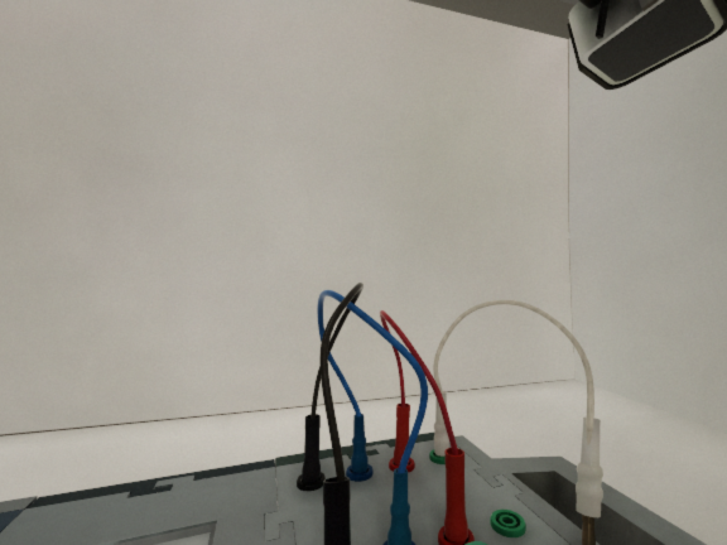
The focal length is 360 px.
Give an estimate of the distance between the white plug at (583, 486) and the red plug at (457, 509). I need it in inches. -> 1.8 in.
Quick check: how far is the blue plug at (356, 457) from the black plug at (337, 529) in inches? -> 3.5 in.
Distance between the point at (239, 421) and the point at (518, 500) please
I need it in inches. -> 15.2 in.
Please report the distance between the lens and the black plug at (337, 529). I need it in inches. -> 3.6 in.
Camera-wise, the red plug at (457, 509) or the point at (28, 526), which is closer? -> The red plug at (457, 509).
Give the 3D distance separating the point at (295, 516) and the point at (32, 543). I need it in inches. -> 3.7 in.
